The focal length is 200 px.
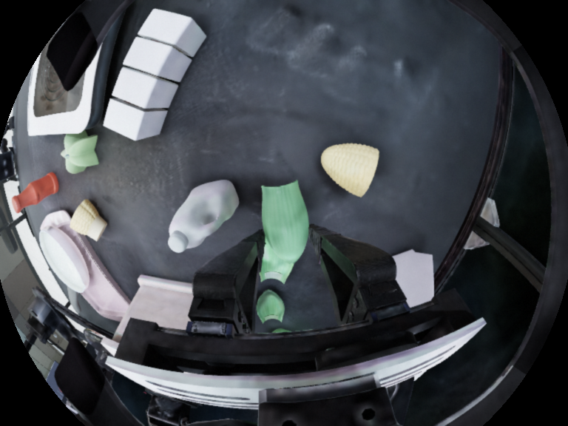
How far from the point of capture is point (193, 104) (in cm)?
12.9

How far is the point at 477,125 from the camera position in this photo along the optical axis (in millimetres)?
137

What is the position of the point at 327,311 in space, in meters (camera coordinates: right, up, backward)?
(0.058, -0.133, -0.244)

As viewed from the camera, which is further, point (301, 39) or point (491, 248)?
point (491, 248)

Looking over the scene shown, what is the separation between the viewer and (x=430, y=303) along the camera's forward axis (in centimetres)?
6.7

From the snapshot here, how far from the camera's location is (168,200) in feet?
0.537

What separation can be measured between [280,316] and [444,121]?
0.949 feet

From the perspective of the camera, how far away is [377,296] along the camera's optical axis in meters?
0.071

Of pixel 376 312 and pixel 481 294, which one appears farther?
pixel 481 294

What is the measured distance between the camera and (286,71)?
12.3cm

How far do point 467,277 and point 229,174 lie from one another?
32.6 centimetres

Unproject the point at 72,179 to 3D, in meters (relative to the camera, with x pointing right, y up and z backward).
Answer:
(-0.253, 0.040, -0.141)

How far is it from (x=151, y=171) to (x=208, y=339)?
0.153m

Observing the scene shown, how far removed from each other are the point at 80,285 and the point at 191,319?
0.332 meters

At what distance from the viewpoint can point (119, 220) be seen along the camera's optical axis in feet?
0.556

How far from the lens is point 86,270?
0.179 meters

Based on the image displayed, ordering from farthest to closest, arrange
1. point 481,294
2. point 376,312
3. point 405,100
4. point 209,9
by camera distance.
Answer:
1. point 481,294
2. point 405,100
3. point 209,9
4. point 376,312
